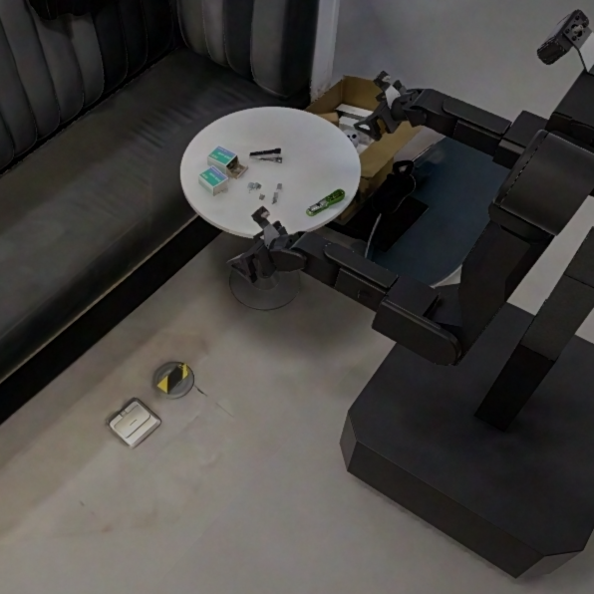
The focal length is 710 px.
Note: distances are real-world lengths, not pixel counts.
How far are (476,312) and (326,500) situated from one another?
0.92 meters

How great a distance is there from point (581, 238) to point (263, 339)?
1.15 metres

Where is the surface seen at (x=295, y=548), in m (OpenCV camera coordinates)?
(-0.009, 0.680, 1.910)

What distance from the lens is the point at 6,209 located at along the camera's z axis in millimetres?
1973

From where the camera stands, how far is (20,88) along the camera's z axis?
1.97 meters

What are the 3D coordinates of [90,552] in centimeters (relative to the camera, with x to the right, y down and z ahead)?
(-56.6, 70.3, 185.1)

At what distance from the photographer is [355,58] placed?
124.25 inches

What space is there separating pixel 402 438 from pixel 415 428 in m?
0.04

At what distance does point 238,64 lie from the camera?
2.31 metres

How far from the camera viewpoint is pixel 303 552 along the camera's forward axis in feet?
6.25

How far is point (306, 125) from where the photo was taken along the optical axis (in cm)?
210.9

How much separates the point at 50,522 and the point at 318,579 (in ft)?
2.47

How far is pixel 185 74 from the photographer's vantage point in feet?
7.75

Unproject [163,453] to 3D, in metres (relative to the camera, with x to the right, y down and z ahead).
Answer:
(-0.393, 0.464, 2.038)

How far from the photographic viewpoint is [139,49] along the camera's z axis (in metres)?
2.29

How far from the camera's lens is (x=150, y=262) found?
7.402 ft
